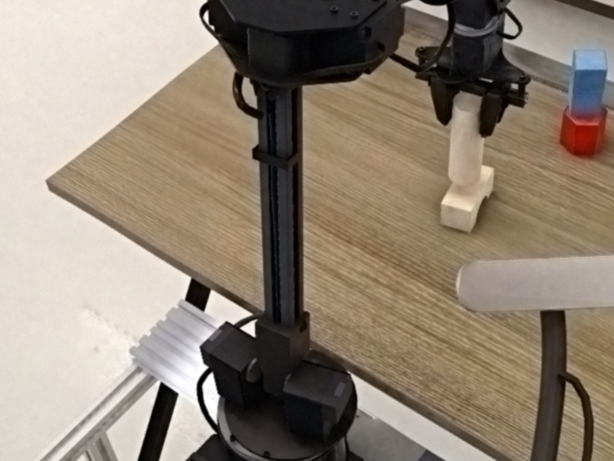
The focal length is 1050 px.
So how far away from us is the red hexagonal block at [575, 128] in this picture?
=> ~1.023 metres.
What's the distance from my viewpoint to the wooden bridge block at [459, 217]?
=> ~0.983 metres.
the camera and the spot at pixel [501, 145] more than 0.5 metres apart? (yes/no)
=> Yes.
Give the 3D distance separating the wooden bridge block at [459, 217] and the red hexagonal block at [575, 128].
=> ~0.152 metres.
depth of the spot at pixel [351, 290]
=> ~0.958 metres.
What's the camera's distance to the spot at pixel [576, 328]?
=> ~0.908 metres.
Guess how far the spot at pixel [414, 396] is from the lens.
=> ~0.876 metres.
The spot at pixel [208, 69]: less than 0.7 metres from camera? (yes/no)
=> No.
